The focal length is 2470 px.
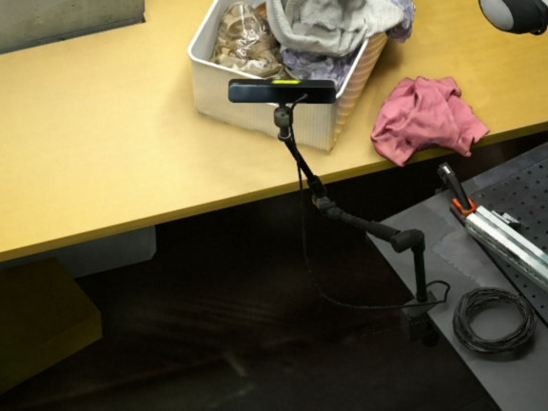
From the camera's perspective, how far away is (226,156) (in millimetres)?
4469

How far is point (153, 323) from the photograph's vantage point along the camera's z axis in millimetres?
5160

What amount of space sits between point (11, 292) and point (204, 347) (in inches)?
16.25

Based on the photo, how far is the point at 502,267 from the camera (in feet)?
14.119

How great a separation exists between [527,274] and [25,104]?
98.2 centimetres

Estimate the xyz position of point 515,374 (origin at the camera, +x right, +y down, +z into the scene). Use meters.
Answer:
(0.407, 0.285, 4.182)

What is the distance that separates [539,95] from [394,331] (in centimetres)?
78.6

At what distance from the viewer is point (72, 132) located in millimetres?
4502

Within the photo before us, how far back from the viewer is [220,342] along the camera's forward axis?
5132mm

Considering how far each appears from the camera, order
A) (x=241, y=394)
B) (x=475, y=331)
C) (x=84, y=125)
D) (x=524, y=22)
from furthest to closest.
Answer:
(x=241, y=394)
(x=84, y=125)
(x=475, y=331)
(x=524, y=22)

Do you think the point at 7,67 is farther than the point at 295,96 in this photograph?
Yes

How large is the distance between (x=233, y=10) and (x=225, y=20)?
2.4 cm

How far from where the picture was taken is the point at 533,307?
13.966 feet

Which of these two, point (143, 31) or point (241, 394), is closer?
point (143, 31)

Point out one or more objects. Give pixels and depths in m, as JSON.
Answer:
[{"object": "pink cloth", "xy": [448, 116], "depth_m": 4.455}]

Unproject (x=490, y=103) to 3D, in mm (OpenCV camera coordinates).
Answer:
(398, -188, 4553)

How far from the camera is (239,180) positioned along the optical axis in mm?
4434

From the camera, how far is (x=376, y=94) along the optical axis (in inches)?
179.70
